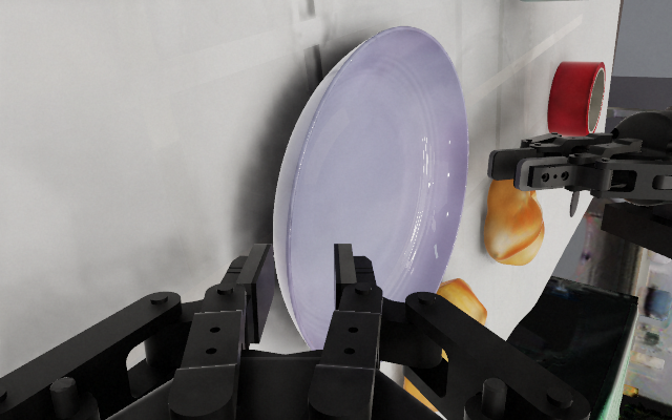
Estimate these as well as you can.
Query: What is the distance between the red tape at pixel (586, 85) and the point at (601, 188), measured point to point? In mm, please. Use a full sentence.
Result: Between the red tape at pixel (586, 85) and the point at (601, 188), the distance is 314 mm.
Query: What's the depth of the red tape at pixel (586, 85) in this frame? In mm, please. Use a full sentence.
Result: Along the camera's viewing axis, the red tape at pixel (586, 85) is 599 mm out.
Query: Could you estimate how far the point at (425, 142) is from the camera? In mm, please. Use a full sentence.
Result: The distance from the camera to the point at (425, 142) comes out to 358 mm.
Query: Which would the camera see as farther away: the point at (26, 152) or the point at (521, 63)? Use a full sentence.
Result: Comparing the point at (26, 152) with the point at (521, 63), the object at greater depth is the point at (521, 63).
